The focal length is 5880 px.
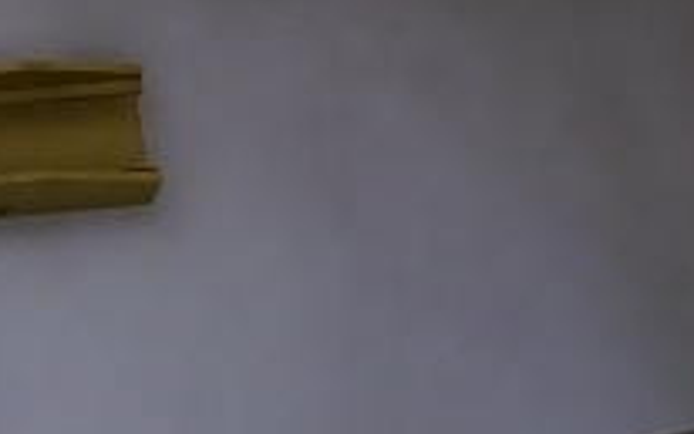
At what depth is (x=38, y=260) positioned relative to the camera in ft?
4.772

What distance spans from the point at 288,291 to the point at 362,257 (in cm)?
2.2

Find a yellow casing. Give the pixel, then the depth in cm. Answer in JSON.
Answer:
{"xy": [5, 119], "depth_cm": 146.4}

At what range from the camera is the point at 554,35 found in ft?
4.946

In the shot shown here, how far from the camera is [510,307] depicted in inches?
58.07

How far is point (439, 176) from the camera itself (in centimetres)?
148.5

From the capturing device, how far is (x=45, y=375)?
1443 mm

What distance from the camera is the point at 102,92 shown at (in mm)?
1463

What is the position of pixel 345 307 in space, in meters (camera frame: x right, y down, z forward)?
(0.000, 0.023, 1.466)

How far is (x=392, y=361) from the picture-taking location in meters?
1.463

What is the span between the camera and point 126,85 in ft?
4.806

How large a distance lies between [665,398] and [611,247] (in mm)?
42

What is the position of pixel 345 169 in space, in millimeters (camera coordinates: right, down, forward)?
(0, -12, 1481)

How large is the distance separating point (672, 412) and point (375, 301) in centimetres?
7.9
